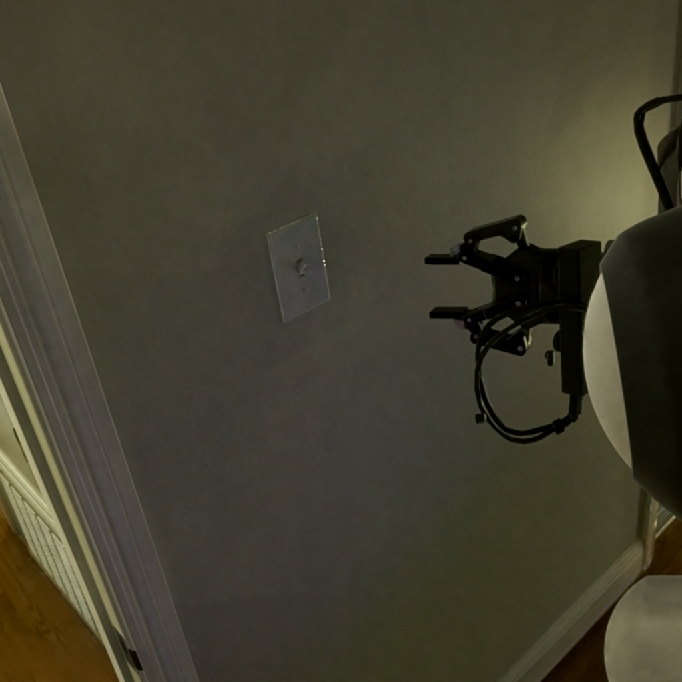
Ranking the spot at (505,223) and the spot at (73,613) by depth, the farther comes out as the spot at (73,613).
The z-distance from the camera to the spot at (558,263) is 26.1 in.
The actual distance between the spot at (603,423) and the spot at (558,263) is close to 17.2 in.
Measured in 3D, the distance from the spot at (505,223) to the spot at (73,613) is 79.7 in.
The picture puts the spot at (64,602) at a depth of 90.7 in.
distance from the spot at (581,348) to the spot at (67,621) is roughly 80.7 in
